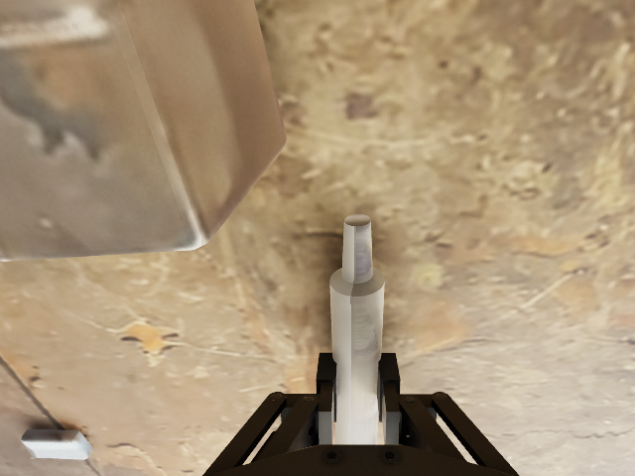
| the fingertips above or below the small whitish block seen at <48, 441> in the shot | above |
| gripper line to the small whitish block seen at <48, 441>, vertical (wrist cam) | 64 mm down |
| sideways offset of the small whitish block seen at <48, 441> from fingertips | 155 mm to the left |
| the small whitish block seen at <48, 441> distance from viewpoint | 219 mm |
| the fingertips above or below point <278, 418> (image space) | above |
